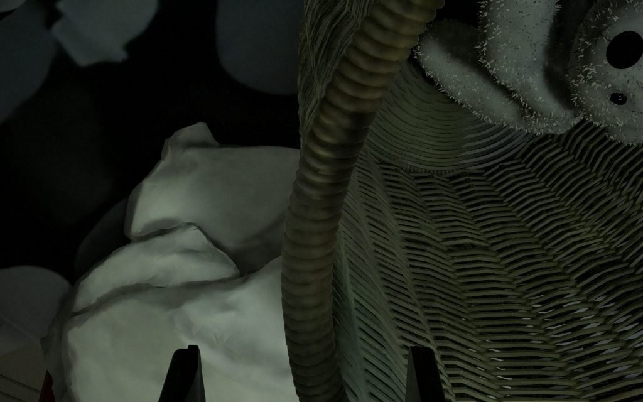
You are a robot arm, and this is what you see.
How far across, left or right, is the point at column 557, row 125 from the jaws, in m? Use signs: + is left.
-0.139
How far across, left or right, is the point at column 156, row 237 from the jaws, in m? Positive means left.
0.100
Distance from the jaw tips to the point at column 557, row 125 along the approach axis, in m?
0.225
the point at column 309, row 55 less than 0.2 m from the end effector fingertips
yes
How far must the jaws travel forward to reach the level of the point at column 156, row 237, in m?
0.243
